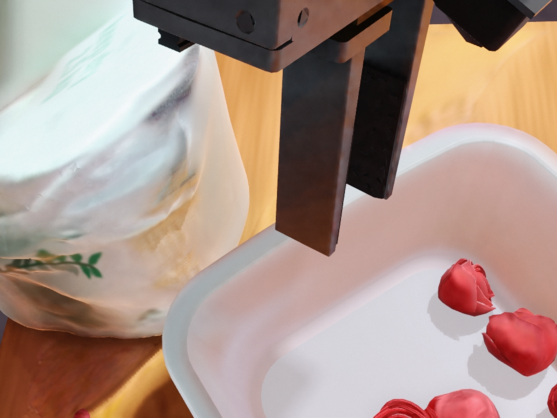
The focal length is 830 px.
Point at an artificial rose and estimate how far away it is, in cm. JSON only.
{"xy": [513, 338], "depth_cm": 39.3}
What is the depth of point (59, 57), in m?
0.359
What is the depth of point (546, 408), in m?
0.401
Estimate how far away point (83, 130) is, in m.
0.319
